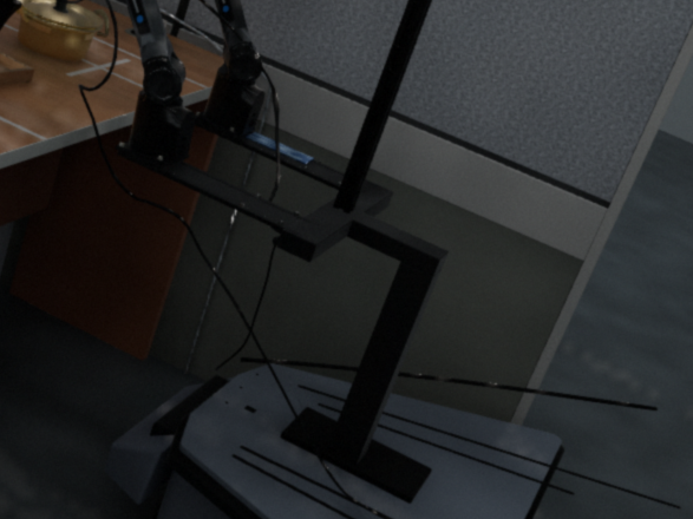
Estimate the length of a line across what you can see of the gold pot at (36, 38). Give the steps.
Real size ≈ 16.7 cm
Edges: (17, 31), (107, 36)
Size in the image = √((107 - 17)² + (36 - 31)²) = 90 px
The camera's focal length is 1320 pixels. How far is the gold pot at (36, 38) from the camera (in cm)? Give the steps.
Depth = focal length · real size / size in the image = 1320 · 16.7 / 90 = 244.9 cm
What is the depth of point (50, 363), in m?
2.952
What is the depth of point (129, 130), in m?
2.947
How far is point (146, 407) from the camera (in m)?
2.919
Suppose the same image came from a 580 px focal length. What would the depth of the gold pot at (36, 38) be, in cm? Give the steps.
Depth = focal length · real size / size in the image = 580 · 16.7 / 90 = 107.6 cm
